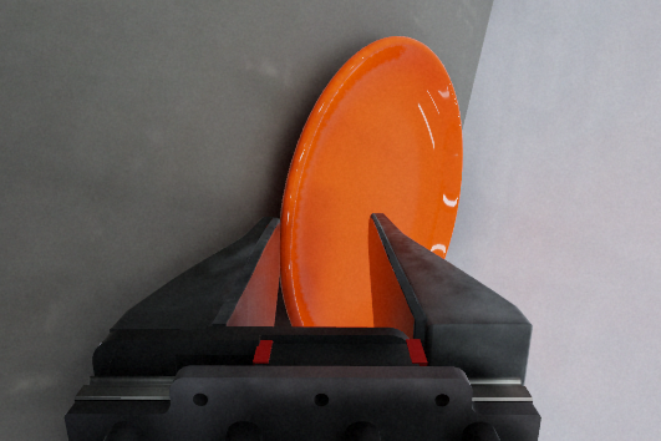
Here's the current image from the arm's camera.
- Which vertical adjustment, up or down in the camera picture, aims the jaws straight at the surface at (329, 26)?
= up
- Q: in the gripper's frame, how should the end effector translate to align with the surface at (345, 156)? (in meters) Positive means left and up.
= (-0.009, 0.027)
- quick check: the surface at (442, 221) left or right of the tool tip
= right
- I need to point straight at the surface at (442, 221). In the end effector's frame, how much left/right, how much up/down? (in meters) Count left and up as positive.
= (-0.068, -0.022)
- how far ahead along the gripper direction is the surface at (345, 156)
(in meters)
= 0.041
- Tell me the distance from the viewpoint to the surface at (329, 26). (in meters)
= 0.189
